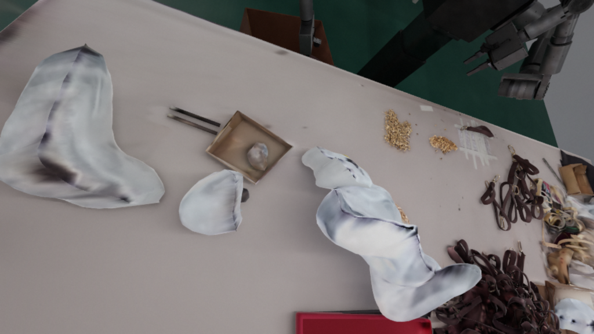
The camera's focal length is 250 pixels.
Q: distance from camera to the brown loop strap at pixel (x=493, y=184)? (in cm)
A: 105.0 centimetres
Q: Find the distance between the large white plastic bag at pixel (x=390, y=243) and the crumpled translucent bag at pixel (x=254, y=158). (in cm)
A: 36.3 centimetres
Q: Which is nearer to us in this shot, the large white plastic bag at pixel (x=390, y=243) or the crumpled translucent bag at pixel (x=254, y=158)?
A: the large white plastic bag
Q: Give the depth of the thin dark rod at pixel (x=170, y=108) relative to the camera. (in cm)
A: 61.5 centimetres
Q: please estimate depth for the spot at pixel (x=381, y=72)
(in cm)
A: 134.5 centimetres
